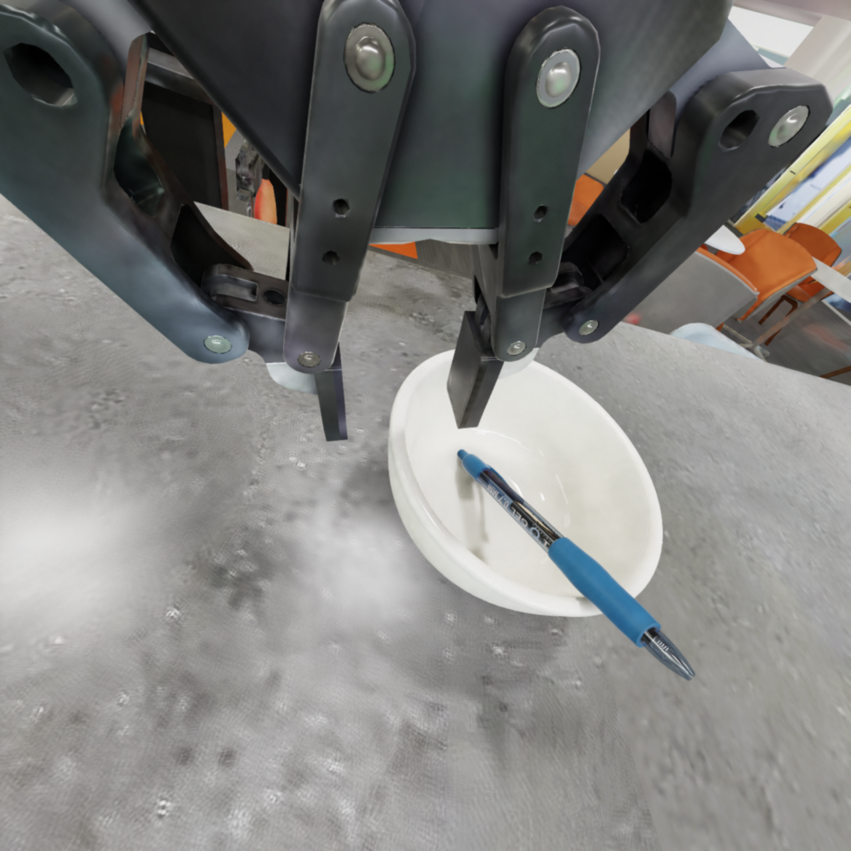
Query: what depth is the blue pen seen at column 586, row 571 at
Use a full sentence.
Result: The range from the camera to the blue pen seen at column 586, row 571 is 5 inches.
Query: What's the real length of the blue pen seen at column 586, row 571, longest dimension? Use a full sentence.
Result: In the real world, the longest dimension of the blue pen seen at column 586, row 571 is about 5 inches.
